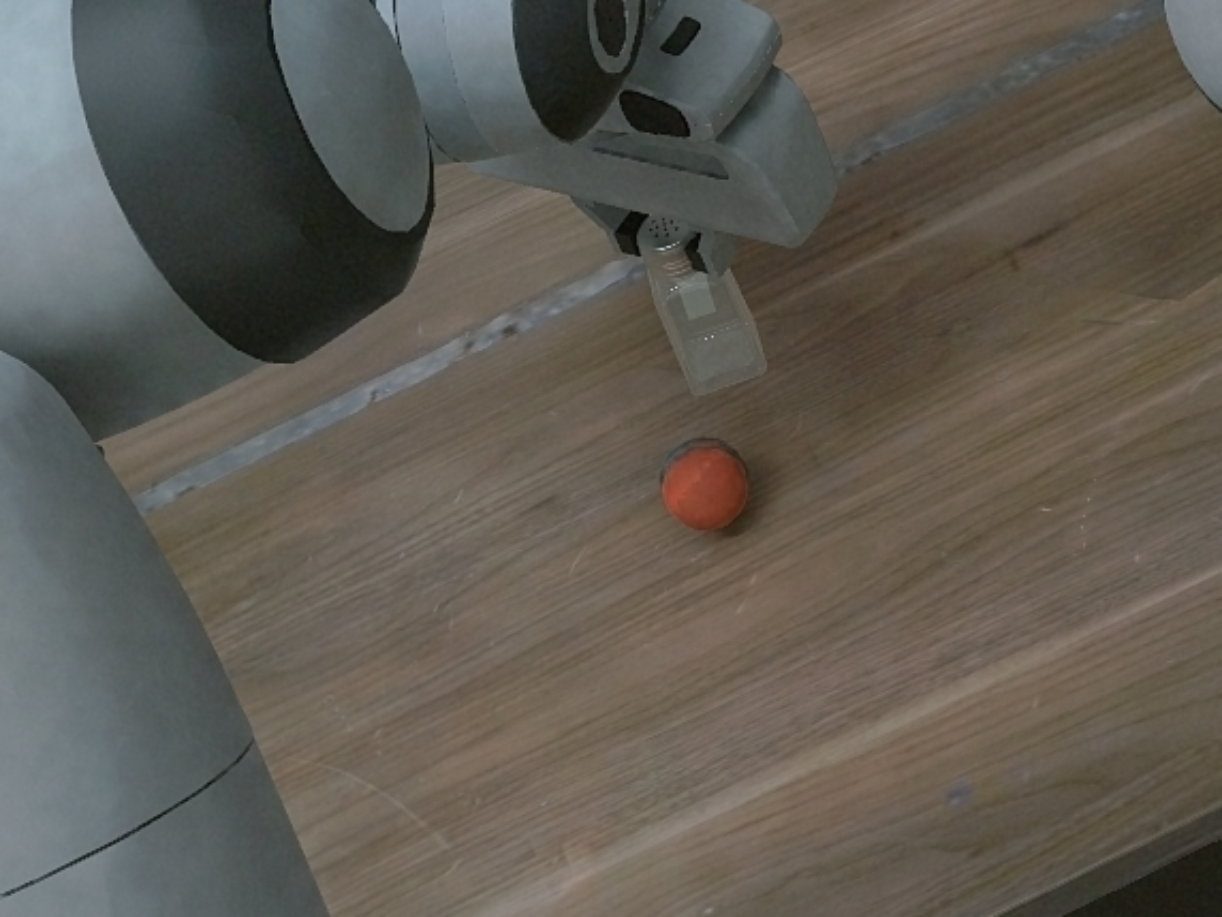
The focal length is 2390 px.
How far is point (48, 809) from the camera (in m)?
0.452
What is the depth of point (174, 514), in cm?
128.9
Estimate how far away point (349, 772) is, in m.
1.142
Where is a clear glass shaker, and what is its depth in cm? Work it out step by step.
Position in the image: (712, 355)
Endpoints: (668, 338), (747, 305)
Span in the image = √((747 − 668)² + (338 − 305)²) = 86 px
True span ≈ 4.4 cm
Depth = focal length × true span / span in the image = 2390 × 4.4 / 86 = 122.3 cm
